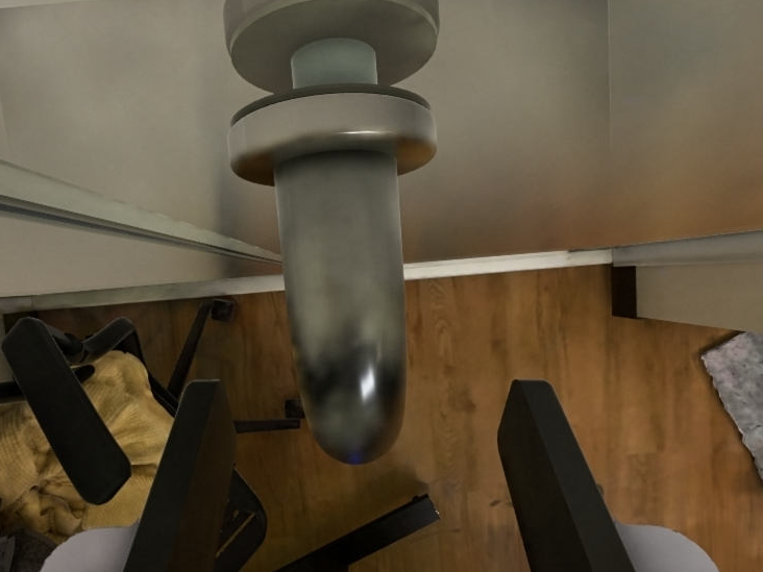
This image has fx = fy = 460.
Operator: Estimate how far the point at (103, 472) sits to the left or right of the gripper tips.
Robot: 233 millimeters to the left
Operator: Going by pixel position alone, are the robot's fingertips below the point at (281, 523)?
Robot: No
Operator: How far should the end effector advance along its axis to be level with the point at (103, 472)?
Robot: 170 millimeters
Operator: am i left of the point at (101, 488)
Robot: No
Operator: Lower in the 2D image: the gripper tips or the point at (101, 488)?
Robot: The point at (101, 488)
